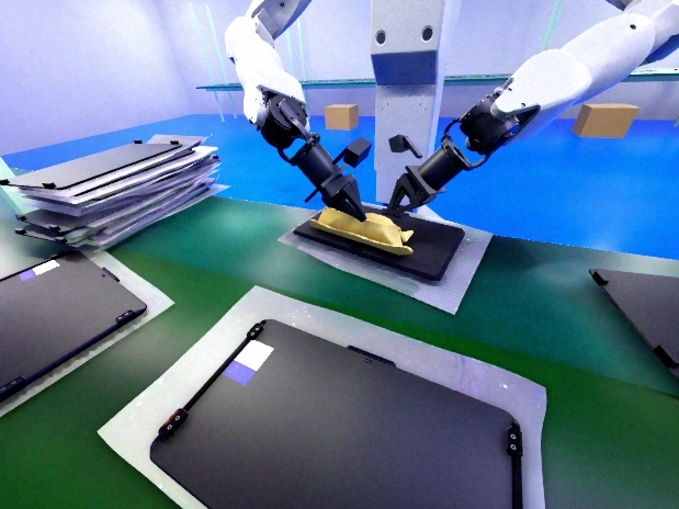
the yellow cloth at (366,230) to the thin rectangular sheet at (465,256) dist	20 centimetres.
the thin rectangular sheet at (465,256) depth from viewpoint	52 centimetres.
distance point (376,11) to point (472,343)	81 centimetres.
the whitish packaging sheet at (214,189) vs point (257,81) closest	Point (257,81).
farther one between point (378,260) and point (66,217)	Point (66,217).
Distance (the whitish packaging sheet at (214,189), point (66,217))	37 centimetres.
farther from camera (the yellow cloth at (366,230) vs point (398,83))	Point (398,83).
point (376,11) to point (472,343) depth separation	31 centimetres.
